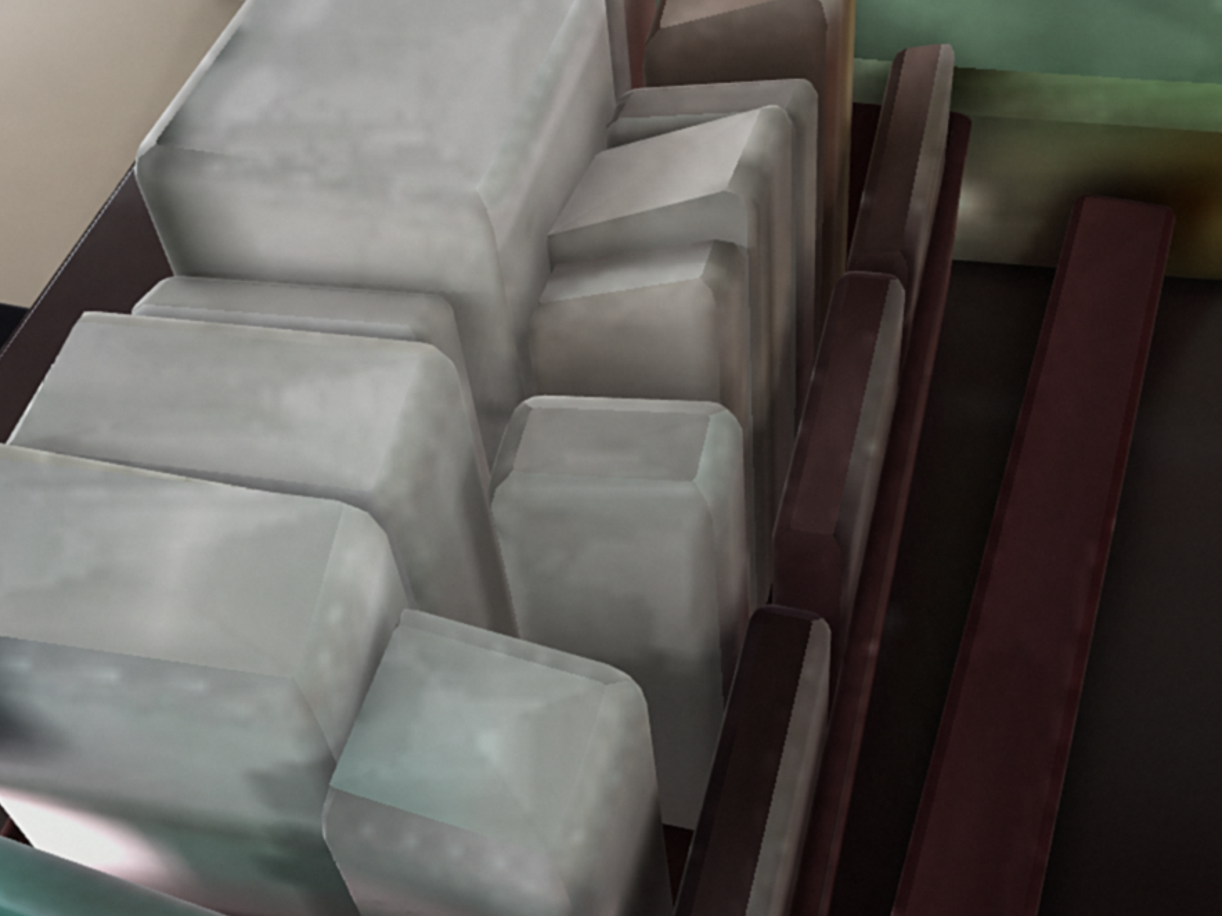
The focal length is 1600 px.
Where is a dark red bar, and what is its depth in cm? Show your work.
Position in the image: (999, 728)
Edge pixels: (963, 632), (1086, 663)
Size in the image = √((1086 - 963)² + (663 - 632)²) = 127 px
Physical size ≈ 1.5 cm
Depth = focal length · physical size / size in the image = 1600 · 1.5 / 127 = 18.9 cm
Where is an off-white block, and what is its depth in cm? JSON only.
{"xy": [658, 191], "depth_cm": 17.3}
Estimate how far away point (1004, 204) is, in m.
0.256
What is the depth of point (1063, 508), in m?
0.207
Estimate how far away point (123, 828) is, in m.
0.166
